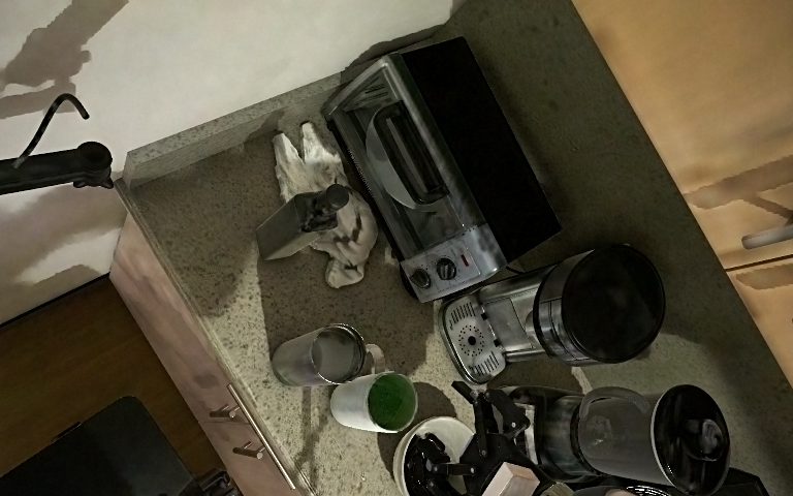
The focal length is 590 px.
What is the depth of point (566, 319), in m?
0.809
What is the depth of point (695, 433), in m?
0.811
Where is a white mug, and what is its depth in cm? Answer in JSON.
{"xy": [394, 391], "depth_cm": 90.0}
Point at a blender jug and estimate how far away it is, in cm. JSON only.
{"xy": [620, 433], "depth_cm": 87.3}
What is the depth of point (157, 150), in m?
0.809
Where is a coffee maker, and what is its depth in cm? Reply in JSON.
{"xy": [590, 306], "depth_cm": 82.9}
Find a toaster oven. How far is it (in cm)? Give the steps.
Location: (454, 152)
Edges: (382, 56), (495, 273)
Apparent size = √((495 − 382)² + (273 − 56)²) = 245 px
Actual size ≈ 37.6 cm
Depth = focal length × actual size ÷ apparent size = 590 × 37.6 ÷ 245 = 90.5 cm
